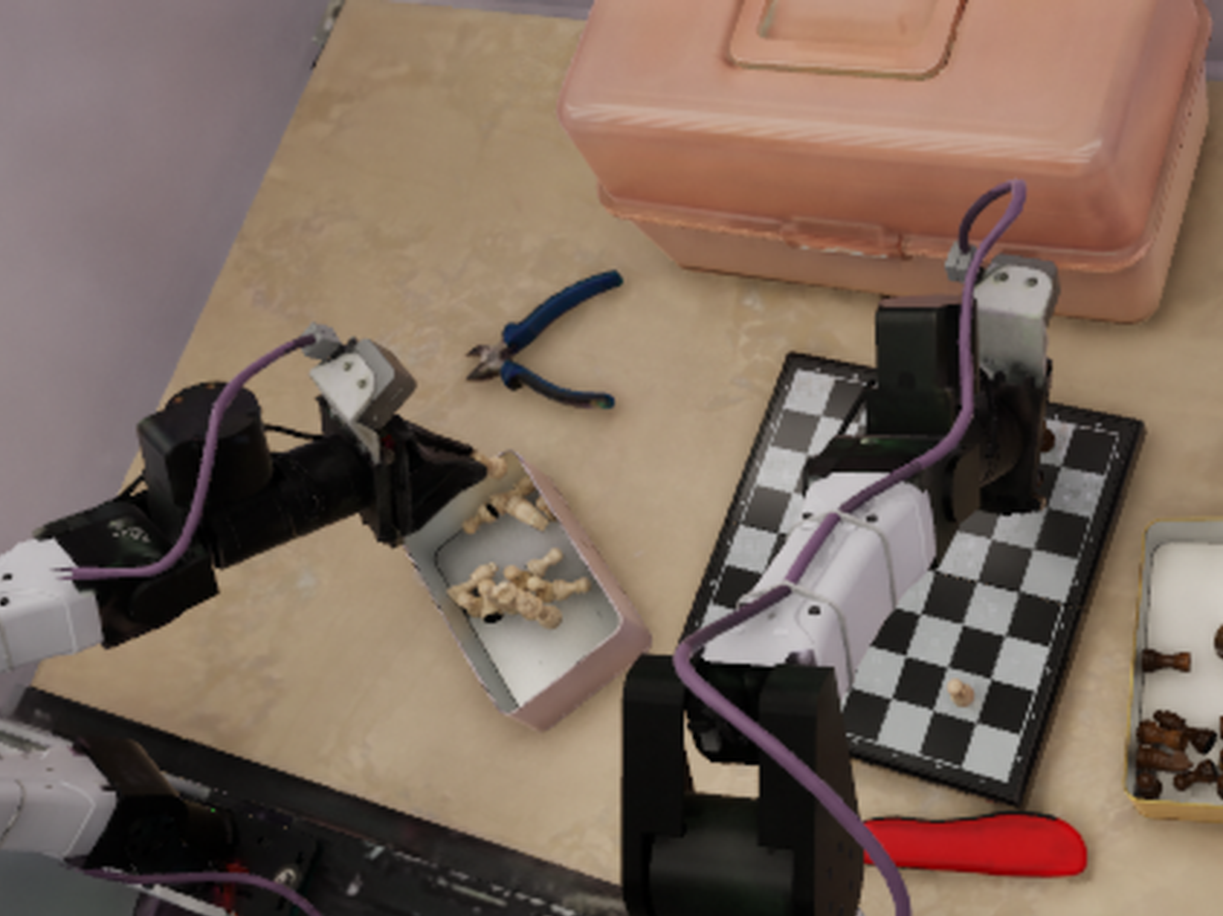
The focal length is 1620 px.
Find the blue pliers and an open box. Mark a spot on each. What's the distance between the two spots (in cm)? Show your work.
Blue pliers: at (485, 369), depth ≈ 132.6 cm
Open box: at (514, 676), depth ≈ 123.1 cm
Gap across the image ≈ 25.0 cm
Depth gap = 132.6 - 123.1 = 9.5 cm
Straight-line distance = sqrt(gap across the image^2 + depth gap^2) = sqrt(25.0^2 + 9.5^2) = 26.7 cm
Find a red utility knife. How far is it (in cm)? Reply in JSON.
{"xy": [1015, 853], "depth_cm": 105.7}
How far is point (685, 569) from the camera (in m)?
1.220
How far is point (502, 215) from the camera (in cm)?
138.9
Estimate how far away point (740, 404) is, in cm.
125.3
